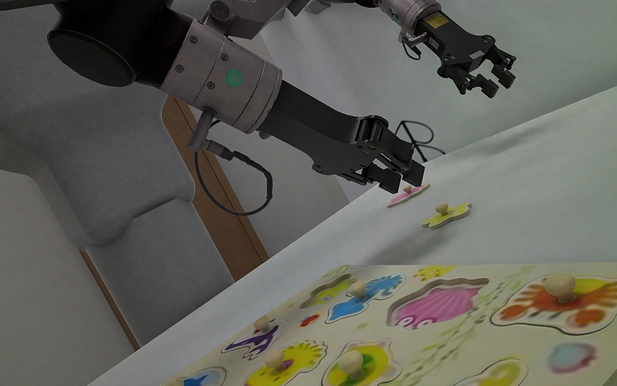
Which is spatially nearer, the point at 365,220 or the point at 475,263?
the point at 475,263

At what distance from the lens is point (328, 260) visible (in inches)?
21.32

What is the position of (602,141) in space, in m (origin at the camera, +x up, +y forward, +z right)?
(0.047, 0.449, 0.270)

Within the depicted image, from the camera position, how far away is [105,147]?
2.211 ft

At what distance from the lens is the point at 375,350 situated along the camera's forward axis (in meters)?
0.25

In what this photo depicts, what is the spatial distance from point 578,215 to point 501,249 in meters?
0.05

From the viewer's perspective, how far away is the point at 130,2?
31.4 centimetres

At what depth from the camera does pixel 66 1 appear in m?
0.29

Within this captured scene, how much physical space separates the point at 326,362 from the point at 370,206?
0.50 metres

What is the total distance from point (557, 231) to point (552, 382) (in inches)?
6.45

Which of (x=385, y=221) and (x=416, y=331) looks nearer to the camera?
(x=416, y=331)

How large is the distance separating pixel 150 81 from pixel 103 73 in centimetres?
3.0

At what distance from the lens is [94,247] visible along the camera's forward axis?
2.258ft

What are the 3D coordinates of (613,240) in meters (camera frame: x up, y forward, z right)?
(-0.025, 0.256, 0.160)

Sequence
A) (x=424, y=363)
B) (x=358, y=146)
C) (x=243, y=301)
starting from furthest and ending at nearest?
(x=243, y=301), (x=358, y=146), (x=424, y=363)

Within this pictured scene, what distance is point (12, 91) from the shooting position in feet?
1.98

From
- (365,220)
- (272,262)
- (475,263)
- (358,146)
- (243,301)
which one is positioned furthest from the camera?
(272,262)

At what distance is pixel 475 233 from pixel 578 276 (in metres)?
0.16

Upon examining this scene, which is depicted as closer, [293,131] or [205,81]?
[205,81]

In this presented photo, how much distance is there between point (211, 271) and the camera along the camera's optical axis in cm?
72.2

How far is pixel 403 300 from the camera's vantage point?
12.00 inches

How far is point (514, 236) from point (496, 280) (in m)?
0.08

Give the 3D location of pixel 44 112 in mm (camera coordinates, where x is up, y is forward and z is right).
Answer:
(102, 621, -336)
